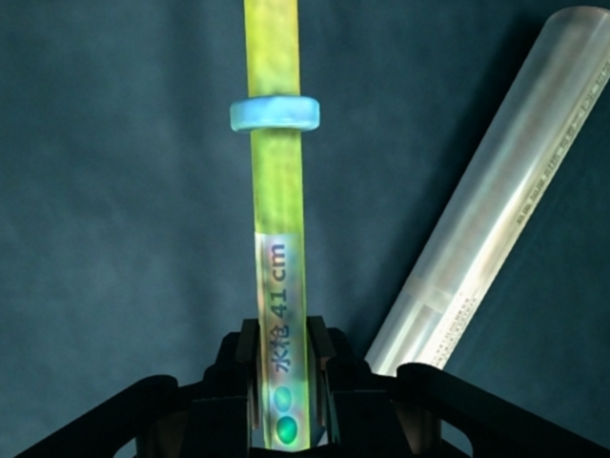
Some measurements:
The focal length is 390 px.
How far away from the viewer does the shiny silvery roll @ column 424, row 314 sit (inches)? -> Close to 8.2 inches.
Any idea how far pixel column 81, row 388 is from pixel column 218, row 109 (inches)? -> Roughly 7.4 inches.
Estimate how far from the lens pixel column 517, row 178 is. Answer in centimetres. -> The depth is 19.8 centimetres.
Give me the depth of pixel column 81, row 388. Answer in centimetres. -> The camera is 23.3 centimetres from pixel column 81, row 388.
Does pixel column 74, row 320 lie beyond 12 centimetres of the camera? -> Yep.
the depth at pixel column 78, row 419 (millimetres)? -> About 86 millimetres.
